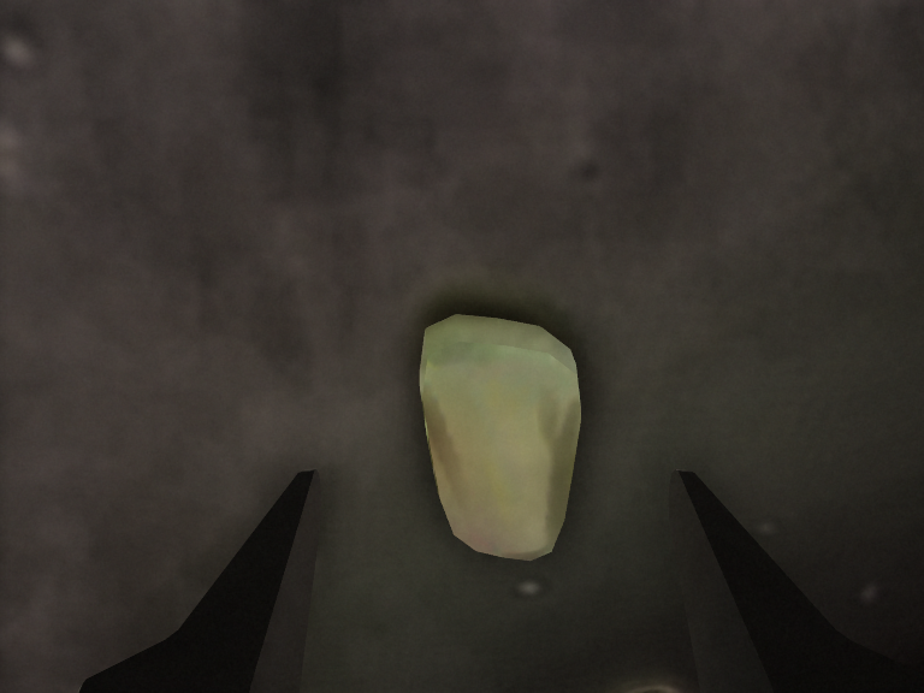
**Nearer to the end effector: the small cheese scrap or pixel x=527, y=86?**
The small cheese scrap.

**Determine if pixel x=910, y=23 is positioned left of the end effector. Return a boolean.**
False

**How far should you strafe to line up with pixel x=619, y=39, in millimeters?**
11 millimeters to the right.

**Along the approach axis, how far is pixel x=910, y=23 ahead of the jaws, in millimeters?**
11 millimeters.

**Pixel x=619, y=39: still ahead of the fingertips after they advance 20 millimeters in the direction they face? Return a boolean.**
False

